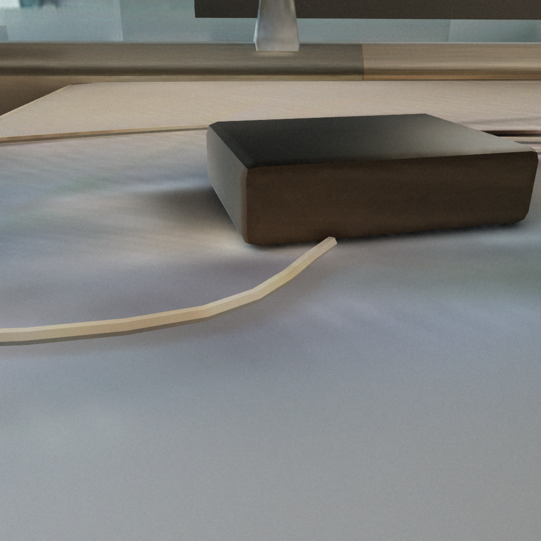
In three-dimensional space, how far apart are pixel (469, 261) and the black power adapter @ (314, 193)?
[A] 5.2 centimeters
[B] 8.9 centimeters
[C] 15.0 centimeters
[D] 25.4 centimeters
Answer: A
Is it pixel (196, 251) or pixel (459, 422) that's farther from the camera?
[A] pixel (196, 251)
[B] pixel (459, 422)
Answer: A
Okay, the black power adapter @ (314, 193) versus pixel (141, 450): which one's closer to the camera?
[A] the black power adapter @ (314, 193)
[B] pixel (141, 450)
Answer: B
Between pixel (278, 4) and pixel (342, 211), which is at greater depth?
[A] pixel (278, 4)
[B] pixel (342, 211)
Answer: A
Depth reading at pixel (469, 261)?
[A] 10.5 centimeters
[B] 6.2 centimeters
[C] 17.6 centimeters
[D] 3.7 centimeters
Answer: C
